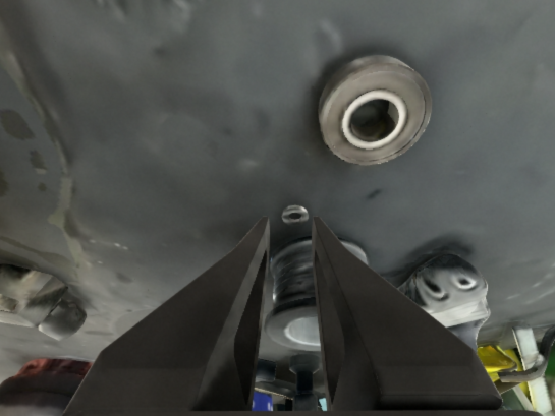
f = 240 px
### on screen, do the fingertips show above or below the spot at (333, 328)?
above

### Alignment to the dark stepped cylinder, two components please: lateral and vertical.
right by 0.017 meters, down by 0.202 meters

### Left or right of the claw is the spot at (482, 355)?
right

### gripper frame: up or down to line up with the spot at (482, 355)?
down

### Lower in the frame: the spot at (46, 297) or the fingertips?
the spot at (46, 297)

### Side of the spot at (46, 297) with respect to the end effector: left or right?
left

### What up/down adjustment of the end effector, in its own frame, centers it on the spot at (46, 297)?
down by 0.064 meters

